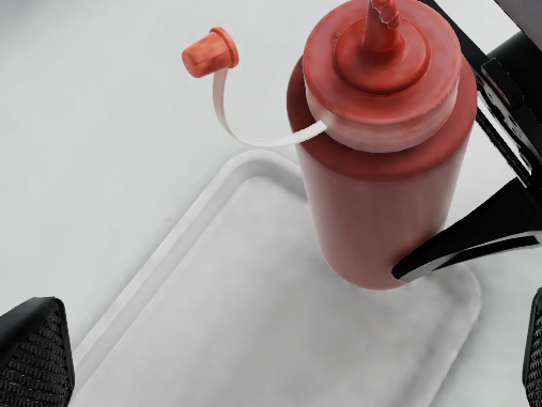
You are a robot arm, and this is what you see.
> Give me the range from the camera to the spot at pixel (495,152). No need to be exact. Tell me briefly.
Depth: 0.44m.
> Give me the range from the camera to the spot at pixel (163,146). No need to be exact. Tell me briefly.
Depth: 0.46m.
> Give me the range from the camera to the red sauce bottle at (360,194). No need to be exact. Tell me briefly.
Depth: 0.23m.
